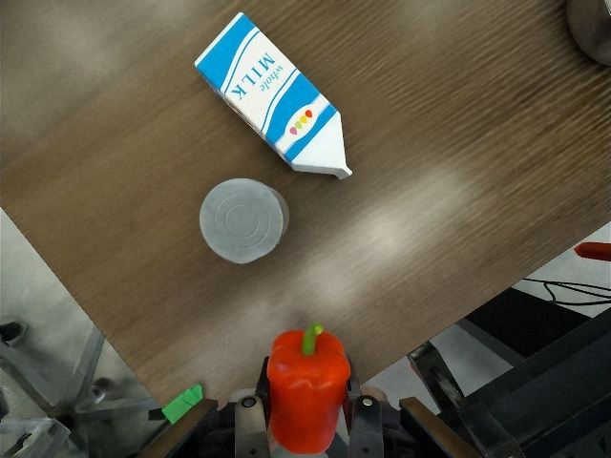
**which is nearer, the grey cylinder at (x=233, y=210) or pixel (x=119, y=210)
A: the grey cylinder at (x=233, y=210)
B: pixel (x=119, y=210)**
A

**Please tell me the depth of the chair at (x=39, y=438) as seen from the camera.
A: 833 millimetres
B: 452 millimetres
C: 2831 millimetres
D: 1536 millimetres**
B

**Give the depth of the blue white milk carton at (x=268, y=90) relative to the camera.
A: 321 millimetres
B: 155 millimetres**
B

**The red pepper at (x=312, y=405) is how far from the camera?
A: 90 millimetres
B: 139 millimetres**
B

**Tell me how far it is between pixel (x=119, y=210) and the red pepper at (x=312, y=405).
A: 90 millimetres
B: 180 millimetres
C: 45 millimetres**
B

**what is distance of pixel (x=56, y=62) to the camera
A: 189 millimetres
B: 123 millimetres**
A

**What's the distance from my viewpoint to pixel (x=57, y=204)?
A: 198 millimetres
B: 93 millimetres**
A

